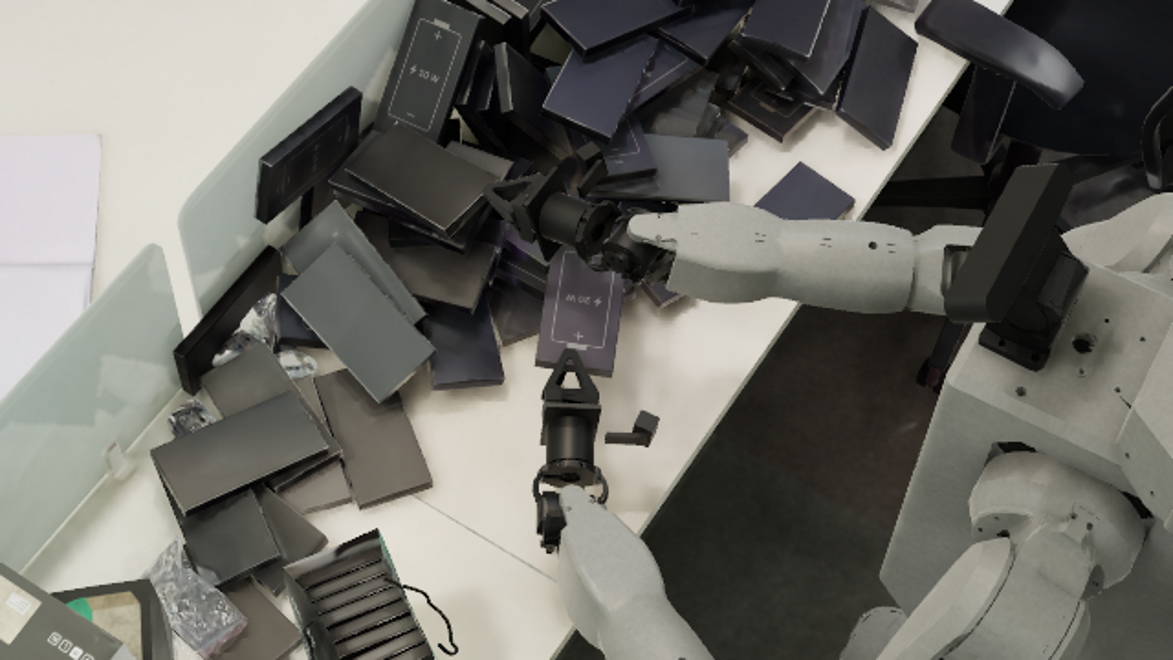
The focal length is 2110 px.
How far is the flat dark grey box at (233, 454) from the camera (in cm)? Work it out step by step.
Actual span ≈ 18.9 cm
Edges: (167, 484), (311, 420)
Apparent span = √((311 − 167)² + (484 − 420)²) = 158 px
Distance = focal length × actual span / apparent span = 2110 × 18.9 / 158 = 252.4 cm
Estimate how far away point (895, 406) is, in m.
3.46
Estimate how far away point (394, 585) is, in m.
2.29
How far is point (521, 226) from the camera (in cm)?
250.1
